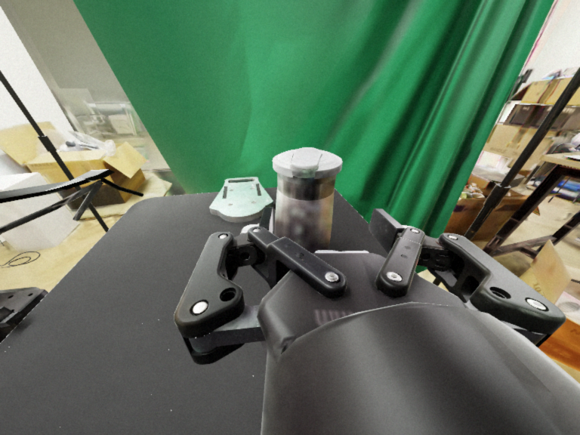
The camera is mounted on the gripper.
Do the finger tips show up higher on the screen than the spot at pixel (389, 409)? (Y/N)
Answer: Y.
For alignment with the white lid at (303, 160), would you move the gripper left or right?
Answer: Left.
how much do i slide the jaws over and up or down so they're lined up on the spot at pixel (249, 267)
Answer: 4.3 inches to the left / 7.5 inches down.
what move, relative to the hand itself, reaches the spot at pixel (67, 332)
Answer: 14.3 inches to the left / 8.1 inches down / 0.8 inches forward.
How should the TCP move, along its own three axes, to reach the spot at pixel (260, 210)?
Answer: 4.1 inches to the left / 5.6 inches down / 12.9 inches forward.
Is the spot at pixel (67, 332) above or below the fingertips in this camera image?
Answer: Below.
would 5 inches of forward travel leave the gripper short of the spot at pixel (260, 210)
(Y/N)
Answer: Y.
